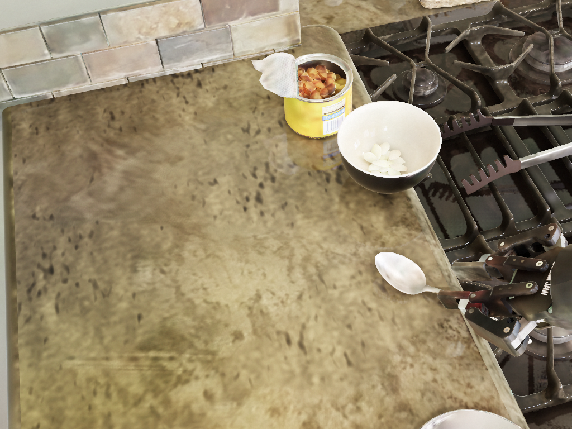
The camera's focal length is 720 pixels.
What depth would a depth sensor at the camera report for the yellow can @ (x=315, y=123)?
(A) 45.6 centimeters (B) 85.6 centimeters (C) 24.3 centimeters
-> (B) 85.6 centimeters
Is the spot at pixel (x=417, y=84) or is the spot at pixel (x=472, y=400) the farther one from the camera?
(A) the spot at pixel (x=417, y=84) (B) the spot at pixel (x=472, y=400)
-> (A) the spot at pixel (x=417, y=84)
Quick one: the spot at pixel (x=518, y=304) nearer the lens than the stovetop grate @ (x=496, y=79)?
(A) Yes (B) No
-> (A) Yes
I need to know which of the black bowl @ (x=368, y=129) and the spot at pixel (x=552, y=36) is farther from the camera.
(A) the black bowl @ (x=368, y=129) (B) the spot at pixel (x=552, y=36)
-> (B) the spot at pixel (x=552, y=36)
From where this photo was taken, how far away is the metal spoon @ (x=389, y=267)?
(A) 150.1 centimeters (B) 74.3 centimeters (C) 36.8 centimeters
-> (B) 74.3 centimeters
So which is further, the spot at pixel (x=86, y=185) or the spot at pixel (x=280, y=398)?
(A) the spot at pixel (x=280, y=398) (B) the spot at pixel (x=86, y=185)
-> (B) the spot at pixel (x=86, y=185)
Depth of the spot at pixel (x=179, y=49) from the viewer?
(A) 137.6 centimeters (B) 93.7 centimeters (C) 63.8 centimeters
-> (B) 93.7 centimeters
